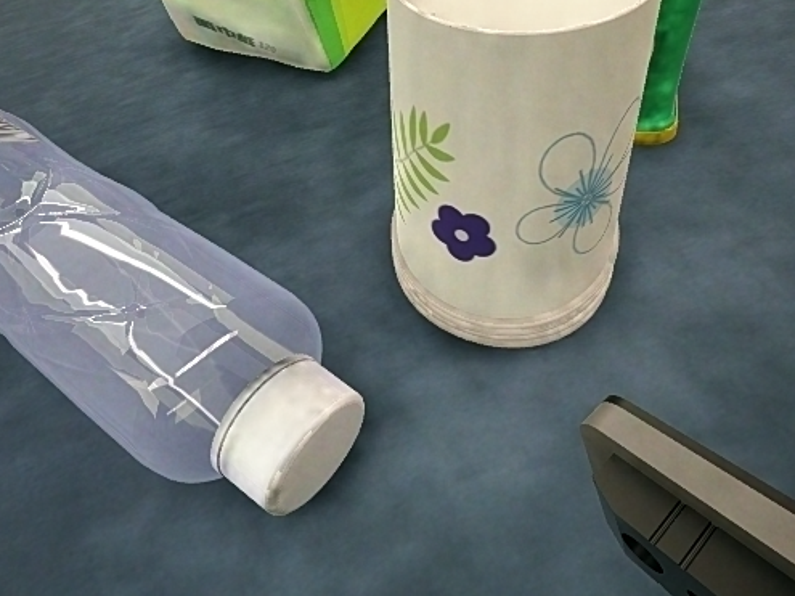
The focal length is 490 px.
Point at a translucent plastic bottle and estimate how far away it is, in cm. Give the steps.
Location: (45, 228)
Edge pixels: (37, 367), (146, 199)
Size in the image = √((146 − 37)² + (367 − 199)²) = 200 px
Physical size ≈ 5.2 cm
Depth = focal length × physical size ÷ size in the image = 490 × 5.2 ÷ 200 = 12.7 cm
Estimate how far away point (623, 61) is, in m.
0.09
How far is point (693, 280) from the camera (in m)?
0.17
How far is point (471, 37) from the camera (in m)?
0.08
